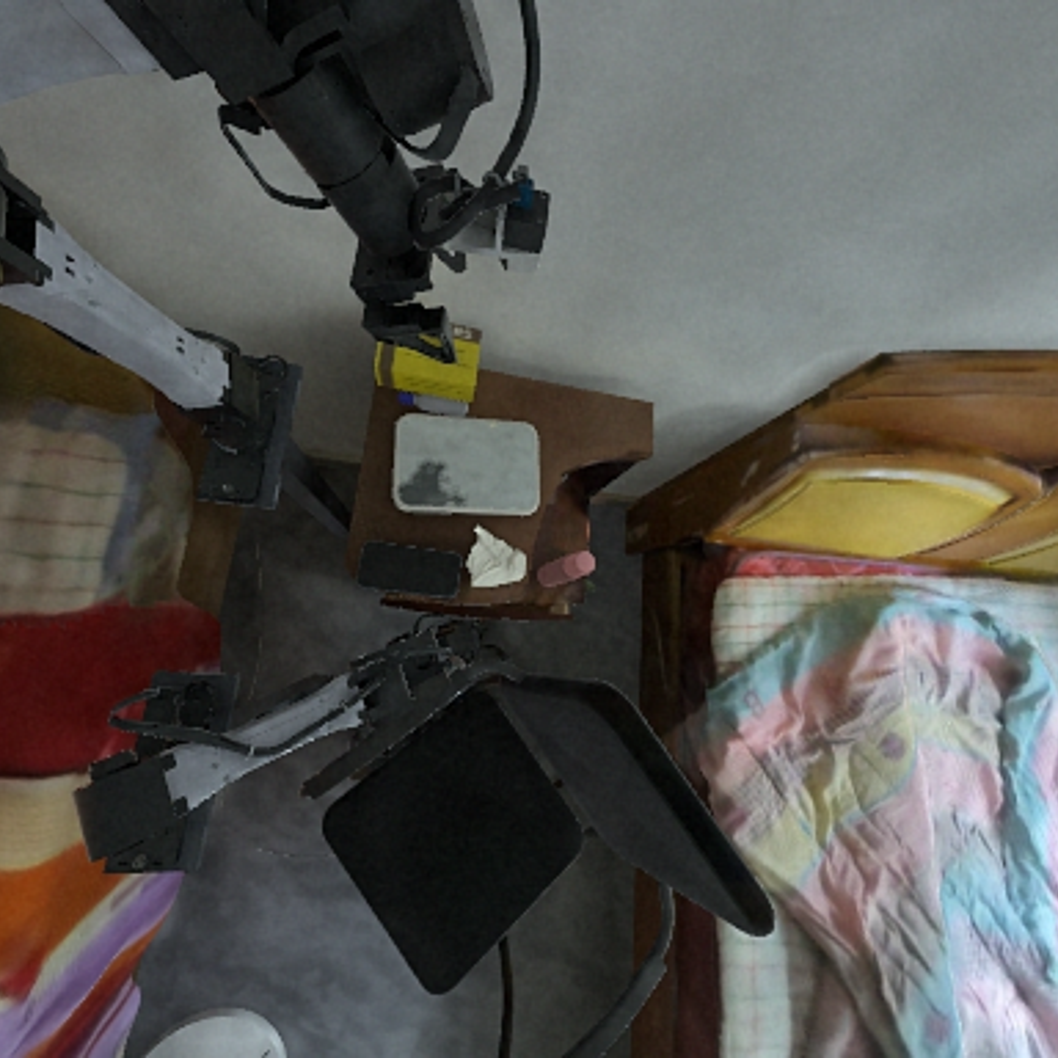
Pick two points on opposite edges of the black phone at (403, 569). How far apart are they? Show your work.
Actual size ≈ 14.5 cm
Edges: (358, 563), (459, 577)
Size in the image = √((459 - 358)² + (577 - 563)²) = 102 px
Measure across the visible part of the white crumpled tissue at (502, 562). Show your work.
Actual size ≈ 9.2 cm
Edges: (468, 554), (525, 569)
Size in the image = √((525 - 468)² + (569 - 554)²) = 59 px
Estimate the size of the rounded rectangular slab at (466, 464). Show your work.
Actual size ≈ 22.5 cm
Edges: (394, 464), (539, 464)
Size in the image = 539 - 394 = 145 px
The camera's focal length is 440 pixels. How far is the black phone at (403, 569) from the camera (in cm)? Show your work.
Distance = focal length · actual size / size in the image = 440 · 14.5 / 102 = 62.5 cm
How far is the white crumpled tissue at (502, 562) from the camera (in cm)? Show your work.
Distance = focal length · actual size / size in the image = 440 · 9.2 / 59 = 68.6 cm
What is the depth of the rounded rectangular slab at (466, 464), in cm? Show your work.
Distance = focal length · actual size / size in the image = 440 · 22.5 / 145 = 68.3 cm
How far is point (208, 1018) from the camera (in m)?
1.070
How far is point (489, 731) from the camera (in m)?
0.964
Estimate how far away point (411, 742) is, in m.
0.923
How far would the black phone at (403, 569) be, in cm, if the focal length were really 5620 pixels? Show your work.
Distance = focal length · actual size / size in the image = 5620 · 14.5 / 102 = 798.9 cm
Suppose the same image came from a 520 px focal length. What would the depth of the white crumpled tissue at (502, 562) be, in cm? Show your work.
Distance = focal length · actual size / size in the image = 520 · 9.2 / 59 = 81.1 cm
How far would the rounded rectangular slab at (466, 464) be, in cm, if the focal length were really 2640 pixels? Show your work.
Distance = focal length · actual size / size in the image = 2640 · 22.5 / 145 = 409.7 cm
